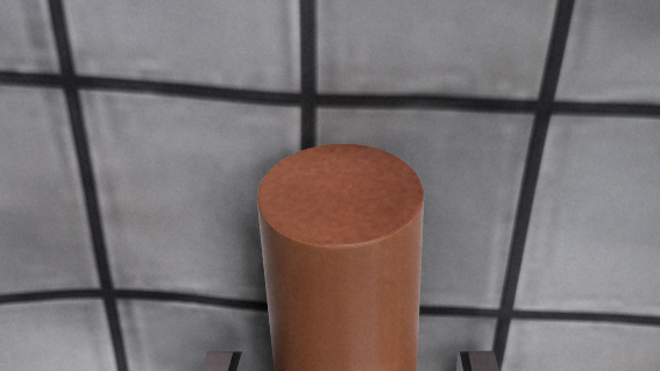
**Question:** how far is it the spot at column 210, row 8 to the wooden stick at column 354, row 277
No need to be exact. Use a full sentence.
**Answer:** In the real scene, the spot at column 210, row 8 and the wooden stick at column 354, row 277 are separated by 5 cm, point to point.

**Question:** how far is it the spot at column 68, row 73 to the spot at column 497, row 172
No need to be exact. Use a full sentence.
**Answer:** In the real scene, the spot at column 68, row 73 and the spot at column 497, row 172 are separated by 7 cm, point to point.

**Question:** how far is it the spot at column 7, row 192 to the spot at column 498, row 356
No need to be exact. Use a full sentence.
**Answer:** In the real scene, the spot at column 7, row 192 and the spot at column 498, row 356 are separated by 10 cm, point to point.

